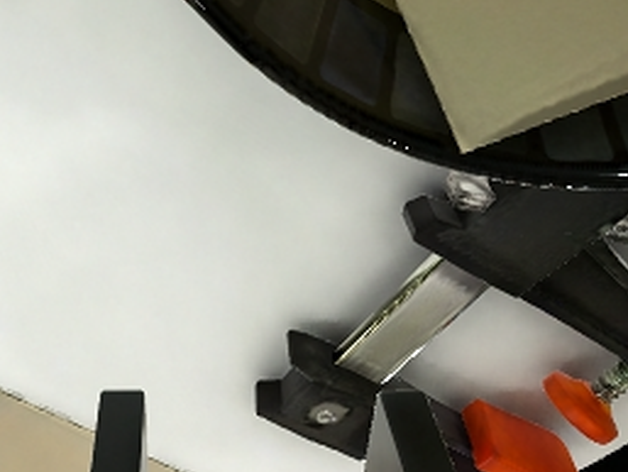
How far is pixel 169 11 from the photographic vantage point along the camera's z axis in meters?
0.17

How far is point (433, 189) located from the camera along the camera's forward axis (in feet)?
0.71

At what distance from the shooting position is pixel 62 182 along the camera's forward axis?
0.20m

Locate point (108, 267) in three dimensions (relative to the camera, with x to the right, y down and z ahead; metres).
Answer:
(-0.062, 0.009, 0.216)

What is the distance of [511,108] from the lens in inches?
5.33

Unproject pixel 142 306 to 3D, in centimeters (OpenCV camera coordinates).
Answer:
(-5.4, 2.2, 22.6)

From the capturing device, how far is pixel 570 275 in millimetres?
223

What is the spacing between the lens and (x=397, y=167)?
0.688 feet

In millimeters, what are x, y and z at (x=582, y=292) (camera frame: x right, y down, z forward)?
(74, 16, 228)

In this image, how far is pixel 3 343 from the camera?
22.7 cm

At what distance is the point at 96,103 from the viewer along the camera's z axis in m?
0.18

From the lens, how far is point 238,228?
214mm
